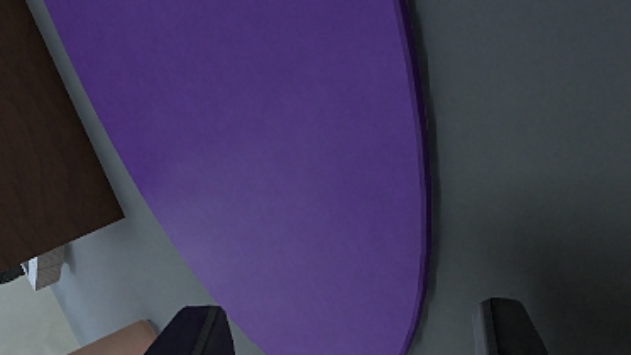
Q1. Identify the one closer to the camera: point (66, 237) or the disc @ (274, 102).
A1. the disc @ (274, 102)

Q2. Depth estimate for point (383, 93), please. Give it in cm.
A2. 10.5 cm

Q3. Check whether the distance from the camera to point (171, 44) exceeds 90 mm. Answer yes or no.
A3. yes

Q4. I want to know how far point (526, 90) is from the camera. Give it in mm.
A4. 84 mm

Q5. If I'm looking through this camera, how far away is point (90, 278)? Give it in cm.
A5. 50.2 cm

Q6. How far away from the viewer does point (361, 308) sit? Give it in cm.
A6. 14.2 cm

